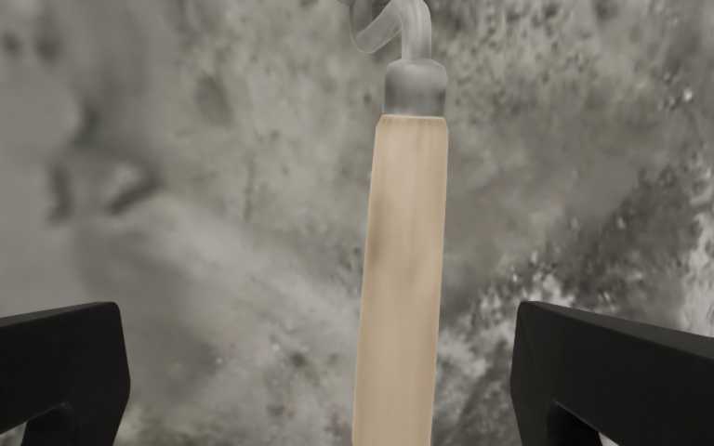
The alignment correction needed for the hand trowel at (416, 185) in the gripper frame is 0.025 m right and 0.010 m down.
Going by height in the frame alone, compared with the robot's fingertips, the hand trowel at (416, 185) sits higher.
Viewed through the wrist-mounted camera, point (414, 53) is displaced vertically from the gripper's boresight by 0.032 m up.
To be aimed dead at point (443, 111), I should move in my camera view up.
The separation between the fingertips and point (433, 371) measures 0.150 m.
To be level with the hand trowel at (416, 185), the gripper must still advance 0.119 m.
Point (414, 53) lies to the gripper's right.
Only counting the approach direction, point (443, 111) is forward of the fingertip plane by 0.130 m.
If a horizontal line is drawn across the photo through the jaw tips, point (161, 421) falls below it.
